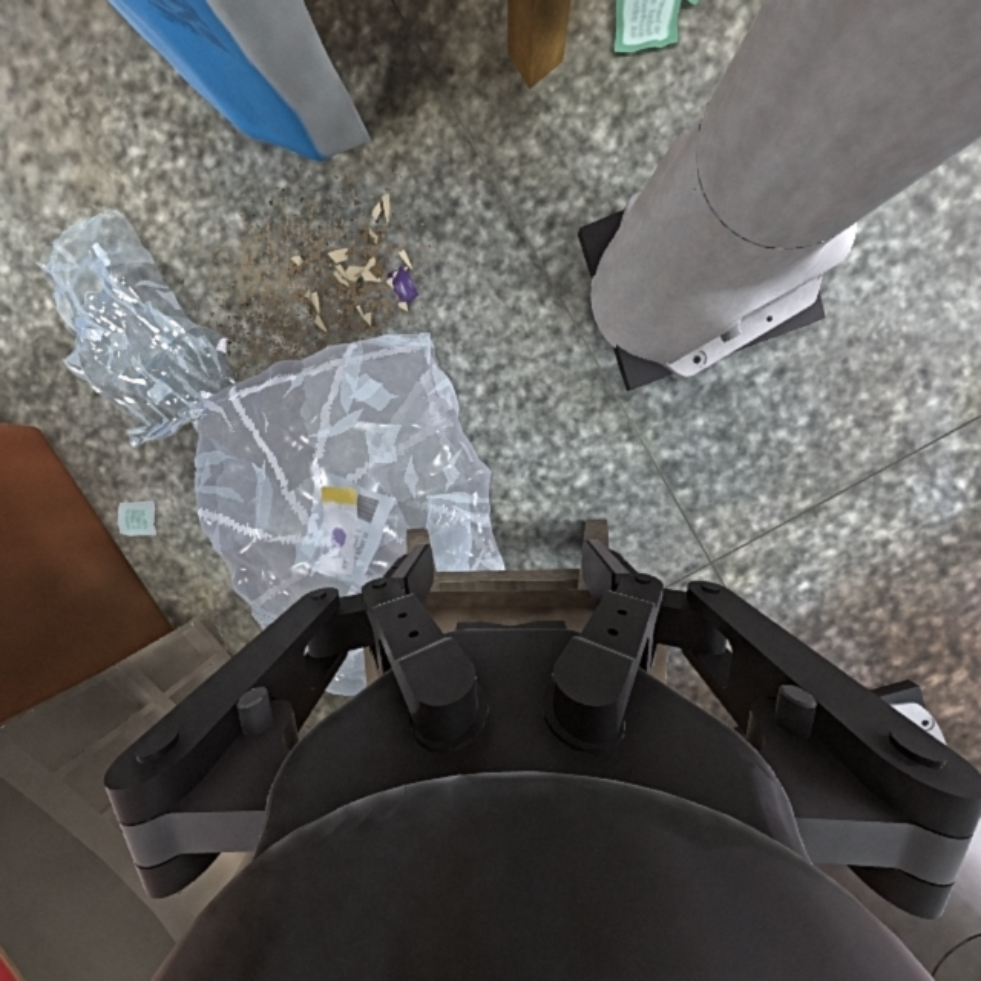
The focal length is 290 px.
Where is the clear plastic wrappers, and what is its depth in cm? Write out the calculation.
Pixel: (92, 267)
Edge pixels: (55, 239), (200, 418)
Size in pixels = sqrt((200 - 55)**2 + (418 - 239)**2) = 230 px
Actual size ~ 23.6 cm
Depth = focal length * actual size / size in pixels = 290 * 23.6 / 230 = 29.8 cm
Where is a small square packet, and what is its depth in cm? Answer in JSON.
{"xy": [135, 521], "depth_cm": 34.9}
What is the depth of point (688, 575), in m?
0.333
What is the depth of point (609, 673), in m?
0.053
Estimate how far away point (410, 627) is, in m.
0.072
